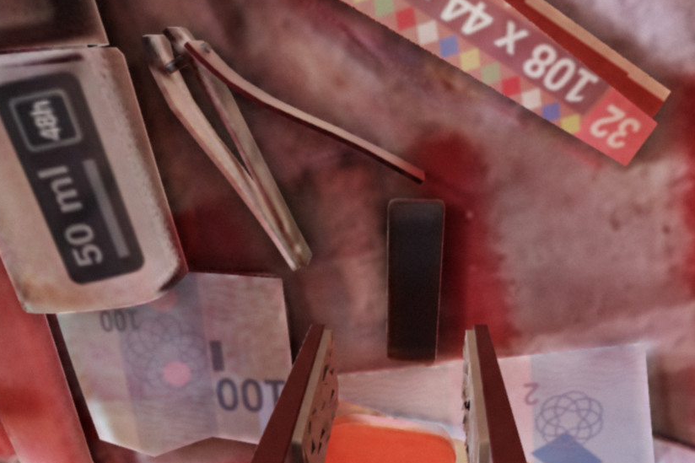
Input: width of the small black block at 410,298?
Output: Somewhere near 1.7 cm.
Input: Which is at a greater distance from the camera, the nail clipper or the small black block at 410,298?
Output: Looks like the small black block.
Input: What's the as-the-crow-flies distance from the small black block at 410,298 to the nail clipper at 212,84?
Output: My estimate is 8.3 cm.
